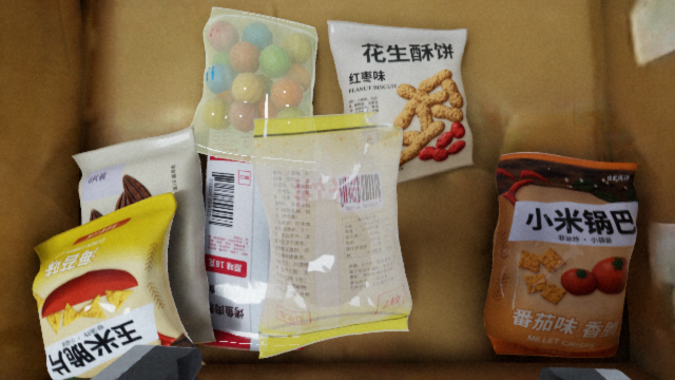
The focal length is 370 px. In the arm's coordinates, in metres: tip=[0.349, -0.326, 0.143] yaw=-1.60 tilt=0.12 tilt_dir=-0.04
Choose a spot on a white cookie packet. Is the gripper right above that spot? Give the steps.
White cookie packet: at (367, 74)
Going straight down, the gripper lands at: (366, 290)
Offset right in the picture ≈ -0.001 m
Offset up in the picture ≈ 0.114 m
Picture right, in the arm's axes = (cos(yaw), sin(yaw)) = (cos(-1.60), sin(-1.60)) = (-0.029, -1.000)
Picture up, in the arm's axes = (-sin(yaw), cos(yaw)) = (1.000, -0.029)
Move = offset right × picture right + offset up × picture up = -0.001 × (-0.029, -1.000) + 0.114 × (1.000, -0.029) = (0.114, -0.002) m
New position = tip + move = (0.349, -0.326) + (0.114, -0.002) = (0.463, -0.328) m
Distance to move = √(0.114² + (-0.002)²) = 0.114 m
Lined up (within 0.02 m)? 0.114 ≥ 0.02, so no
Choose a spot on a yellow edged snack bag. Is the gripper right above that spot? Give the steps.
Yellow edged snack bag: at (300, 184)
Going straight down, the gripper lands at: (366, 290)
Offset right in the picture ≈ -0.035 m
Offset up in the picture ≈ 0.052 m
Picture right, in the arm's axes = (cos(yaw), sin(yaw)) = (cos(-1.60), sin(-1.60)) = (-0.029, -1.000)
Picture up, in the arm's axes = (-sin(yaw), cos(yaw)) = (1.000, -0.029)
Move = offset right × picture right + offset up × picture up = -0.035 × (-0.029, -1.000) + 0.052 × (1.000, -0.029) = (0.053, 0.033) m
New position = tip + move = (0.349, -0.326) + (0.053, 0.033) = (0.402, -0.293) m
Distance to move = √(0.053² + 0.033²) = 0.062 m
Lined up (within 0.02 m)? 0.062 ≥ 0.02, so no
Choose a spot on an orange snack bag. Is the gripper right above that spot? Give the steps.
Orange snack bag: at (572, 211)
Going straight down, the gripper lands at: (366, 290)
Offset right in the picture ≈ 0.104 m
Offset up in the picture ≈ 0.040 m
Picture right, in the arm's axes = (cos(yaw), sin(yaw)) = (cos(-1.60), sin(-1.60)) = (-0.029, -1.000)
Picture up, in the arm's axes = (-sin(yaw), cos(yaw)) = (1.000, -0.029)
Move = offset right × picture right + offset up × picture up = 0.104 × (-0.029, -1.000) + 0.040 × (1.000, -0.029) = (0.037, -0.105) m
New position = tip + move = (0.349, -0.326) + (0.037, -0.105) = (0.386, -0.431) m
Distance to move = √(0.037² + (-0.105)²) = 0.111 m
Lined up (within 0.02 m)? 0.111 ≥ 0.02, so no
